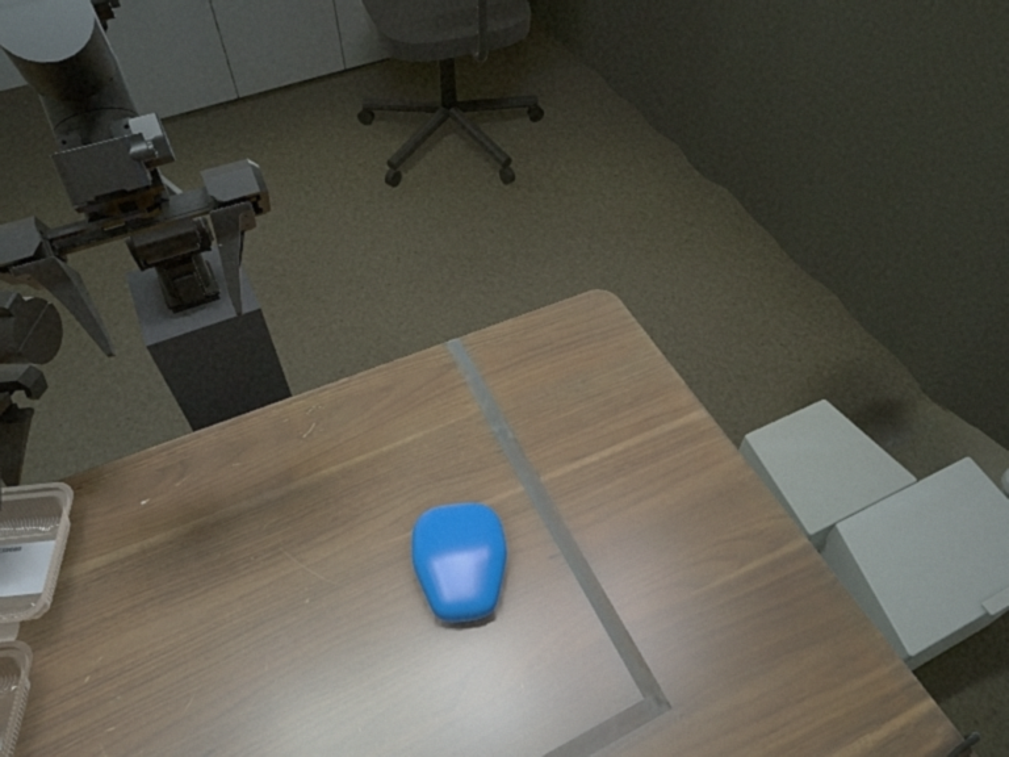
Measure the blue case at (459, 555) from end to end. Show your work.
True size ~ 11.4 cm
Endpoints: (459, 503), (459, 621)
Apparent size = 621 - 503 = 118 px
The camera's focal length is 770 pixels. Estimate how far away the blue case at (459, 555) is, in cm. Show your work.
Depth = focal length * true size / apparent size = 770 * 11.4 / 118 = 74.4 cm
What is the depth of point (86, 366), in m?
2.022
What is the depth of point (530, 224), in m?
2.374
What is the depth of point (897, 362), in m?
2.034
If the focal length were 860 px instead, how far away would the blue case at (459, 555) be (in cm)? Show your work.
Depth = focal length * true size / apparent size = 860 * 11.4 / 118 = 83.1 cm
